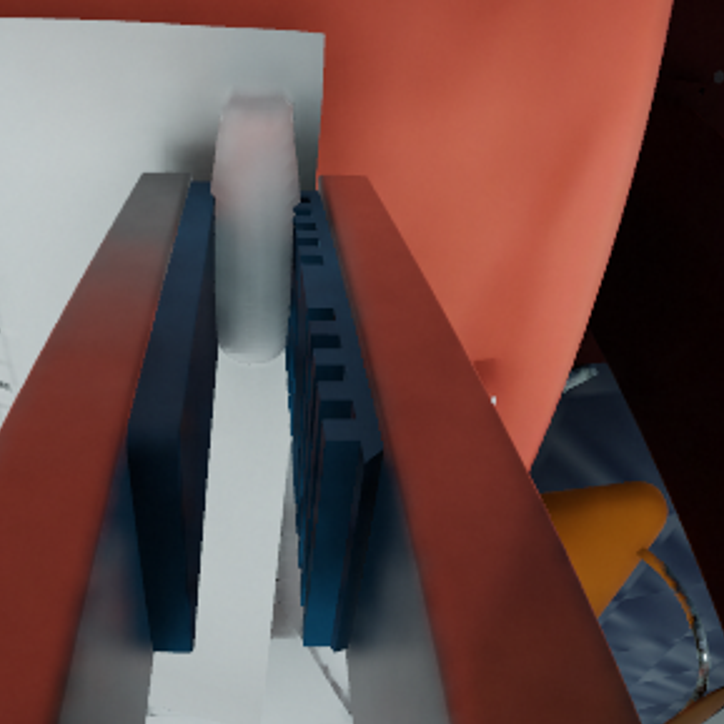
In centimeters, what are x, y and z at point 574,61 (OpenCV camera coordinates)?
(4.0, -5.3, 11.7)

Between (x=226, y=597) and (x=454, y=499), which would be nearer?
(x=454, y=499)

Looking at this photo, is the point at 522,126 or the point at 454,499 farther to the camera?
the point at 522,126

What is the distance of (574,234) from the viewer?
5.68 inches

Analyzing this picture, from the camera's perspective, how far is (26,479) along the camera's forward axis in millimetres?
32

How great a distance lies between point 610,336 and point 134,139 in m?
0.460

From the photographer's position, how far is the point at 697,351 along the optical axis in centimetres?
38.0

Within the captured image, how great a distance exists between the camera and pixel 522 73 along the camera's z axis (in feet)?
0.386

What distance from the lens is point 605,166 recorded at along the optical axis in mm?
133

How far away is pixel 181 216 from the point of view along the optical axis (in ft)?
0.215

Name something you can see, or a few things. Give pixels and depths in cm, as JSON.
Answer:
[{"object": "chair", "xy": [612, 552], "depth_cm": 84.9}]

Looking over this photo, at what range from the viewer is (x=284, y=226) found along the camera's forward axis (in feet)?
0.232

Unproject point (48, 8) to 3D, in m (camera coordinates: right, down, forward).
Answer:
(-0.049, -0.057, 0.096)

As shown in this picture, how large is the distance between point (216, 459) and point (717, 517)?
13.33 inches

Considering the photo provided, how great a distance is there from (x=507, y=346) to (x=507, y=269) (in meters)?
0.023

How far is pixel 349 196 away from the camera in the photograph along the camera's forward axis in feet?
0.236

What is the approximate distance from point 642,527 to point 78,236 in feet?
2.836
